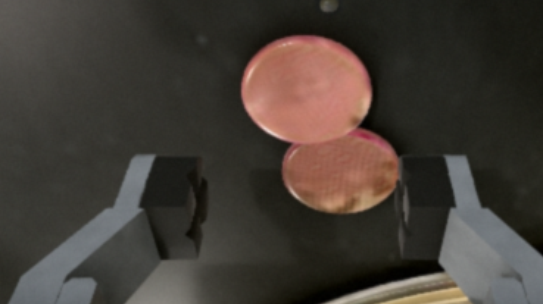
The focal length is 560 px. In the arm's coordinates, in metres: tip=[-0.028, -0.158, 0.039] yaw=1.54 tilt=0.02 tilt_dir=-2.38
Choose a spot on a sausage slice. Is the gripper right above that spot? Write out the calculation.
Sausage slice: pixel (292, 106)
Where the gripper would land: (305, 112)
Offset right in the picture ≈ -0.003 m
Offset up in the picture ≈ 0.002 m
Picture right, in the arm's axes = (cos(yaw), sin(yaw)) = (cos(1.54), sin(1.54)) = (0.031, 1.000)
Picture up, in the arm's axes = (-sin(yaw), cos(yaw)) = (-1.000, 0.031)
Move = offset right * picture right + offset up * picture up = -0.003 * (0.031, 1.000) + 0.002 * (-1.000, 0.031) = (-0.002, -0.003) m
Target = tip + move = (-0.028, -0.158) + (-0.002, -0.003) = (-0.030, -0.161) m
Distance to move = sqrt((-0.002)^2 + (-0.003)^2) = 0.004 m
Lined up (within 0.02 m)? 0.004 < 0.02, so yes
